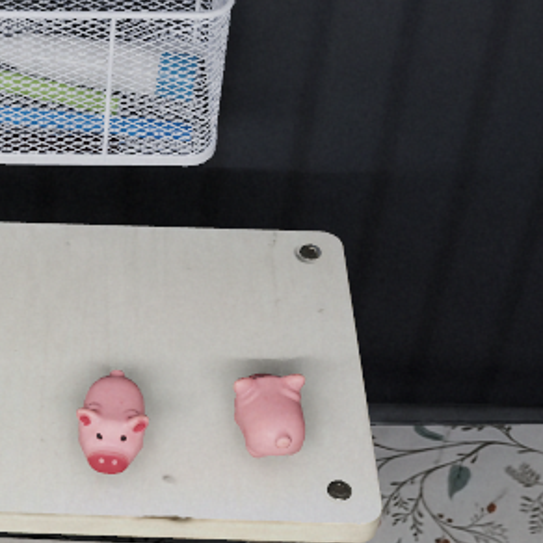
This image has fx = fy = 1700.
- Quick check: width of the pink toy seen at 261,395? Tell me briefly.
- To grasp the pink toy seen at 261,395, the gripper must open about 3.2 centimetres.
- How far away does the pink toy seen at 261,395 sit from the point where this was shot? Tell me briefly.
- The distance from the camera to the pink toy seen at 261,395 is 79.6 centimetres.
